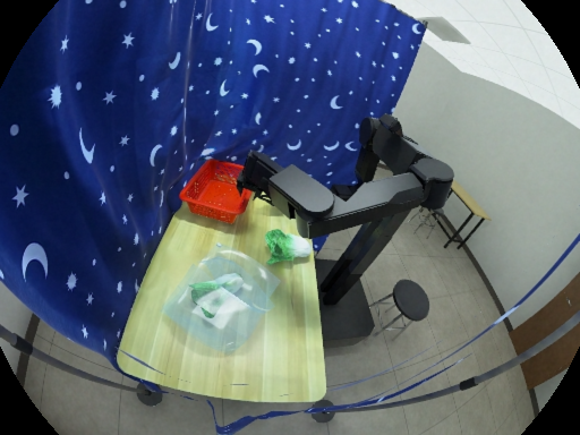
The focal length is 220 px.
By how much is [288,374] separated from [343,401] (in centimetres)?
94.0

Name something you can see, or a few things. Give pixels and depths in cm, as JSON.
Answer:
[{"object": "cabbage", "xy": [283, 244], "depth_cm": 77.1}, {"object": "stool", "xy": [415, 303], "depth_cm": 117.1}, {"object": "red plastic basket", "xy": [216, 209], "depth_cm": 77.6}, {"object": "clear plastic bag", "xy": [254, 293], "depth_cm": 64.5}]

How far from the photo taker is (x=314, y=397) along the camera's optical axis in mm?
463

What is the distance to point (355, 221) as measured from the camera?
1.626 ft

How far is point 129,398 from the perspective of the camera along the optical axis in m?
0.667

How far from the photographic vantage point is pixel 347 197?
1.012 m

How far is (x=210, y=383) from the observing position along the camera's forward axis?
0.426 metres

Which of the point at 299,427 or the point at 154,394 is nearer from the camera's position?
the point at 154,394

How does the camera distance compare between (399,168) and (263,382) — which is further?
(399,168)

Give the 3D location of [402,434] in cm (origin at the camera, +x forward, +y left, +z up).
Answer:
(81.1, -77.0, -148.2)

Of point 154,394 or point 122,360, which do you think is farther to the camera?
point 154,394

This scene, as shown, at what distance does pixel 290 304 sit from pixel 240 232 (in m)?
0.349

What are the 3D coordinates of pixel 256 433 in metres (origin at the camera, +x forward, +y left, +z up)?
(0.762, 0.181, -1.172)

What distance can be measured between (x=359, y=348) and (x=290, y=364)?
107.5 cm

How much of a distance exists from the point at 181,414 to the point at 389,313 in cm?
169.9

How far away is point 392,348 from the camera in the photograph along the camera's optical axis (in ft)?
4.468

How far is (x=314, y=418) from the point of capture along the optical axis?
88.6 cm

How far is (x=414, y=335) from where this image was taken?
1.479m
